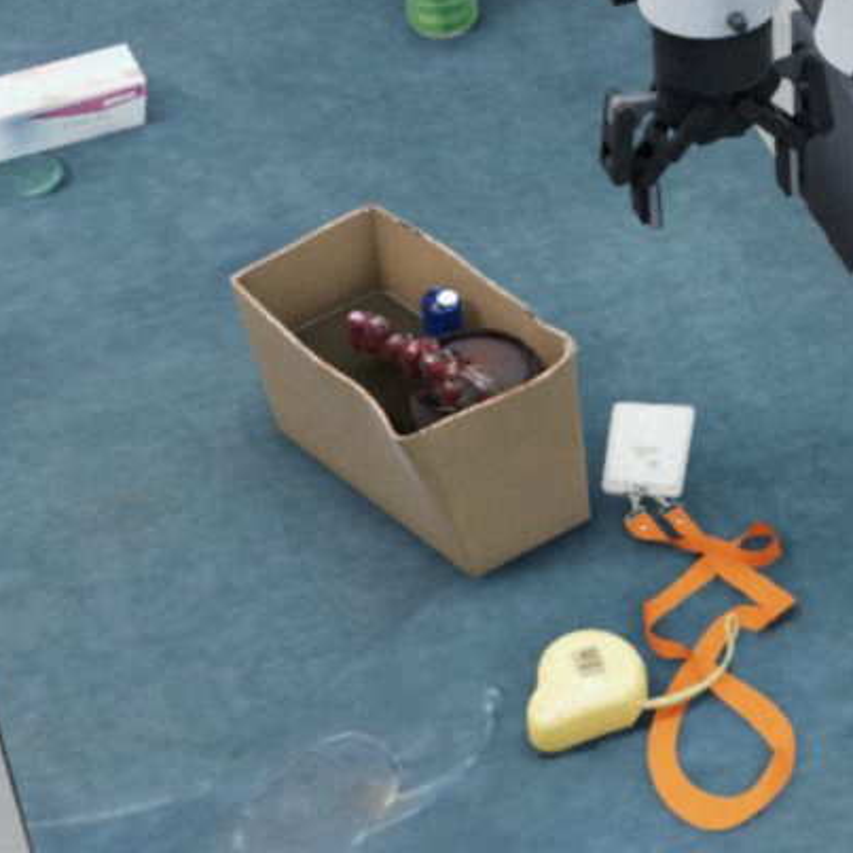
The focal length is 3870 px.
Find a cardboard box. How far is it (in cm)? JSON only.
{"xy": [485, 515], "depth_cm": 266.6}
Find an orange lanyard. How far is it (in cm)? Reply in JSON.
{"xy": [756, 585], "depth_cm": 263.9}
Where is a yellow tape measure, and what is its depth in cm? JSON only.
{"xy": [572, 686], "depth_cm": 255.0}
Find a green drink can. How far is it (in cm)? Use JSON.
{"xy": [439, 5], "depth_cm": 318.9}
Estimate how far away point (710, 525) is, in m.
2.698
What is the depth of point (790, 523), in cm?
268.6
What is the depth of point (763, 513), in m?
2.699
